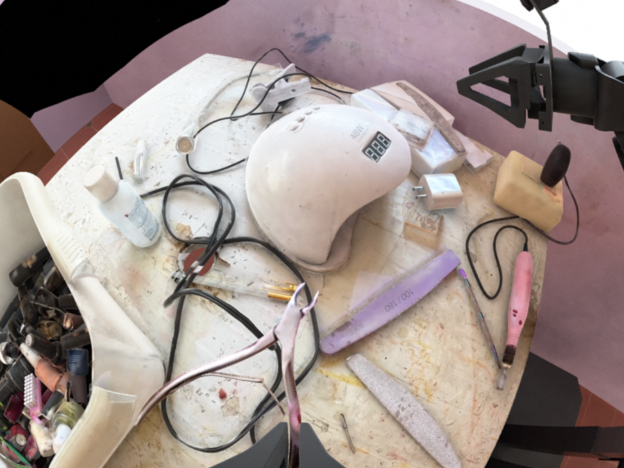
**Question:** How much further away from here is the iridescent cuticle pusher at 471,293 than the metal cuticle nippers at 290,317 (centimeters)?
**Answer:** 16 cm

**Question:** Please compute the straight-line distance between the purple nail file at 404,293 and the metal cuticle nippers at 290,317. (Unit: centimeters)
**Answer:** 19 cm

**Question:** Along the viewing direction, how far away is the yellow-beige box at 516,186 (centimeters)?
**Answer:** 29 cm

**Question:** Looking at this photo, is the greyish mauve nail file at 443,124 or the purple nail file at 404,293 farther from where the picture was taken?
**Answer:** the greyish mauve nail file

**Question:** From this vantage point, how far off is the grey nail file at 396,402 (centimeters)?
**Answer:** 22 cm

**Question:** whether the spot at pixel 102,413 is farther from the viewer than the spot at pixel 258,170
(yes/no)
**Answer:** no

